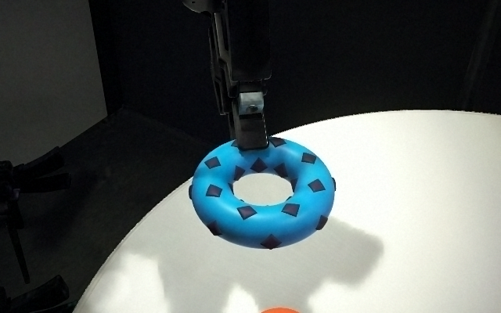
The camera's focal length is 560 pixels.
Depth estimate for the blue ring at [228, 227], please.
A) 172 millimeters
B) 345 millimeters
B
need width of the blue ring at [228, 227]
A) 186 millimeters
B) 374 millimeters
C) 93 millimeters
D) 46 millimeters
C
